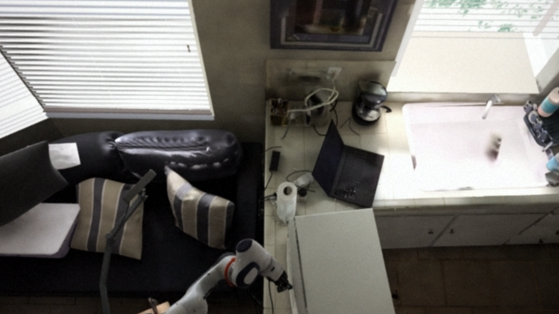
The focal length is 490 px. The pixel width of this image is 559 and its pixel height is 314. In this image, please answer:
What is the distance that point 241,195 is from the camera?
290.2 centimetres

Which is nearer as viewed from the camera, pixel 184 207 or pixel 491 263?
pixel 184 207

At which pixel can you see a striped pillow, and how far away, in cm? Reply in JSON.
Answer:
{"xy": [205, 208], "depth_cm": 266.7}

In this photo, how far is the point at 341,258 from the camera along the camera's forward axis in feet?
6.875

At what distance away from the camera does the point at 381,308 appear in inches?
78.86

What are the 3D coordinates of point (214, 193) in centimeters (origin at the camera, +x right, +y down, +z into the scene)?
(-40.9, 22.8, 309.5)

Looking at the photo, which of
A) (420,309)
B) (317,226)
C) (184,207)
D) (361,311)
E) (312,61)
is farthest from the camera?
(420,309)

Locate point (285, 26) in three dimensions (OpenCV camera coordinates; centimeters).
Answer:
(2.6, -59.9, 226.1)

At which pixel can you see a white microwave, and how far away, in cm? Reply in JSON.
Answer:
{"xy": [322, 291], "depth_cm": 203.2}

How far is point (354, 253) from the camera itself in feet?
6.910

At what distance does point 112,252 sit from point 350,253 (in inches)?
57.64

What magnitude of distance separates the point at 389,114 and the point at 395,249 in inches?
42.82

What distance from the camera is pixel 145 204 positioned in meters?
3.050

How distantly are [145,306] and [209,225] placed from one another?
889 mm

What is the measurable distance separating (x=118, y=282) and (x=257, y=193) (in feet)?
3.143

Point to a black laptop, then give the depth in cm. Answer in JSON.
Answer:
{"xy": [347, 184], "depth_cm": 257.2}

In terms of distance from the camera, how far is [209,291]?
1.811 meters

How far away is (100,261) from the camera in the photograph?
287.9 centimetres

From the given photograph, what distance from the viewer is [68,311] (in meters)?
3.168
